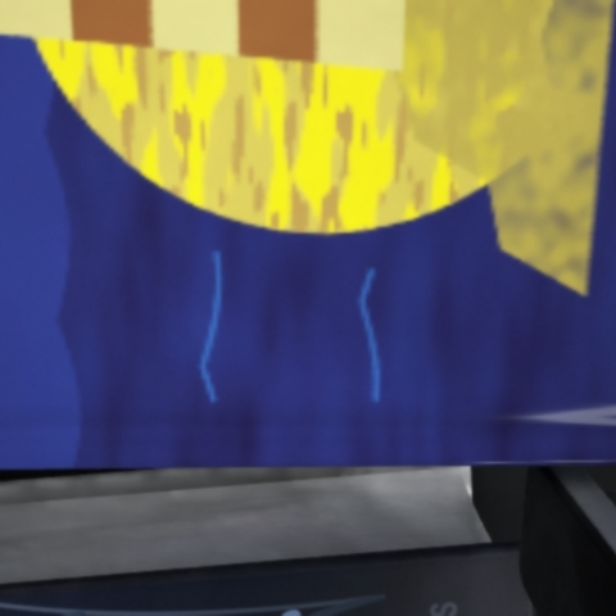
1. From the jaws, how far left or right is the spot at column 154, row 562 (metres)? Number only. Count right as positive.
-0.020
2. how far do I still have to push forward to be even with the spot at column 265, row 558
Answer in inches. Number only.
0.7
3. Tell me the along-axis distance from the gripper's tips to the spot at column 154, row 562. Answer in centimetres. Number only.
2.0
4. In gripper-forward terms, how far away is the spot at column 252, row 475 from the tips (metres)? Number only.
0.043
